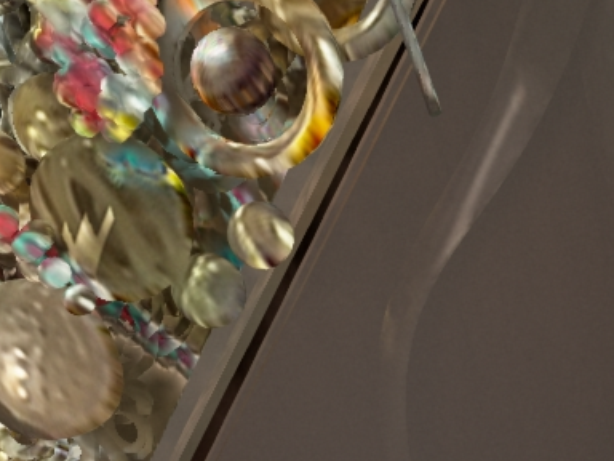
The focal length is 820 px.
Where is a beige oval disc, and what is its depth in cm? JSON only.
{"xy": [63, 359], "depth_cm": 12.9}
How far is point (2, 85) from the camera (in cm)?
12.6
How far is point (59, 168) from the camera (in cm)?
12.0
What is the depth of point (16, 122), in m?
0.122
